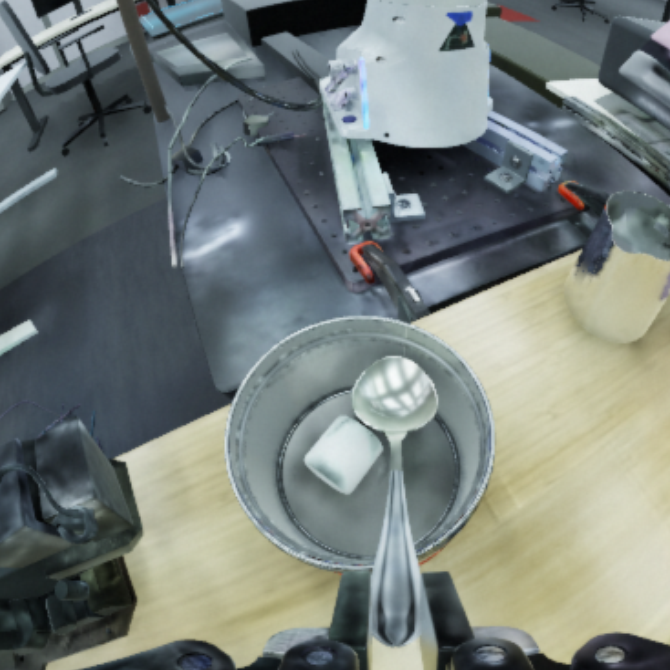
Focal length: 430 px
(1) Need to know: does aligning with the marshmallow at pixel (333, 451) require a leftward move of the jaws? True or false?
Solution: true
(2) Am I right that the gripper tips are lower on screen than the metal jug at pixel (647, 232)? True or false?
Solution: True.
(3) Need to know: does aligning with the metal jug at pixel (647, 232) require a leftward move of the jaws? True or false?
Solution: false
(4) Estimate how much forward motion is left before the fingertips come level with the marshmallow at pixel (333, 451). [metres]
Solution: Around 0.10 metres forward.
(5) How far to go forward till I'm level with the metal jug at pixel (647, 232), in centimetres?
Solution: Estimated 17 centimetres.
